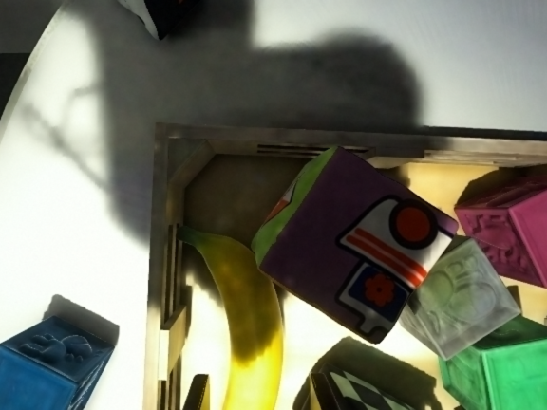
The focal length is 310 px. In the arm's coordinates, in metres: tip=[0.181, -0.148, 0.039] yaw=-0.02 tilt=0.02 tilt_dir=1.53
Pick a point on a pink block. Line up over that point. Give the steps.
Pink block: at (543, 244)
Going straight down, the gripper lands at: (257, 345)
Error right in the picture ≈ 0.171 m
Error up in the picture ≈ 0.065 m
Picture right, in the arm's axes = (cos(yaw), sin(yaw)) = (cos(-0.02), sin(-0.02)) = (1.000, -0.020)
Picture up, in the arm's axes = (-sin(yaw), cos(yaw)) = (0.020, 1.000)
Move = error right · picture right + error up · picture up = 0.171 · (1.000, -0.020) + 0.065 · (0.020, 1.000) = (0.172, 0.062) m
Goal = tip + move = (0.181, -0.148) + (0.172, 0.062) = (0.353, -0.086) m
Length of the move = √(0.172² + 0.062²) = 0.183 m
Lined up to begin with (within 0.02 m)? 0.183 ≥ 0.02, so no
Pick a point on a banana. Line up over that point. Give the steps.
Banana: at (252, 382)
Going straight down, the gripper lands at: (257, 345)
Error right in the picture ≈ -0.004 m
Error up in the picture ≈ -0.023 m
Picture right, in the arm's axes = (cos(yaw), sin(yaw)) = (cos(-0.02), sin(-0.02)) = (1.000, -0.020)
Picture up, in the arm's axes = (-sin(yaw), cos(yaw)) = (0.020, 1.000)
Move = error right · picture right + error up · picture up = -0.004 · (1.000, -0.020) + (-0.023) · (0.020, 1.000) = (-0.004, -0.023) m
Goal = tip + move = (0.181, -0.148) + (-0.004, -0.023) = (0.177, -0.171) m
Length of the move = √((-0.004)² + (-0.023)²) = 0.023 m
Lined up to begin with (within 0.02 m)? 0.023 ≥ 0.02, so no
